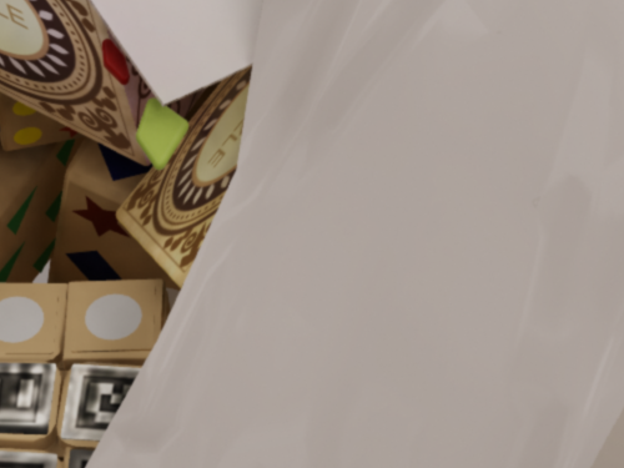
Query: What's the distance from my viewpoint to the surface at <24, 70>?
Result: approx. 50.7 centimetres
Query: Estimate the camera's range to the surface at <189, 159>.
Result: approx. 50.3 centimetres
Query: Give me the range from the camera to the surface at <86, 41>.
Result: approx. 48.7 centimetres
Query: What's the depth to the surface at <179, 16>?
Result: approx. 46.4 centimetres
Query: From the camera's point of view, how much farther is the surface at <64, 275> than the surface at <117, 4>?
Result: approx. 11.3 centimetres
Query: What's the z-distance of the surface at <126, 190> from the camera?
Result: approx. 54.6 centimetres
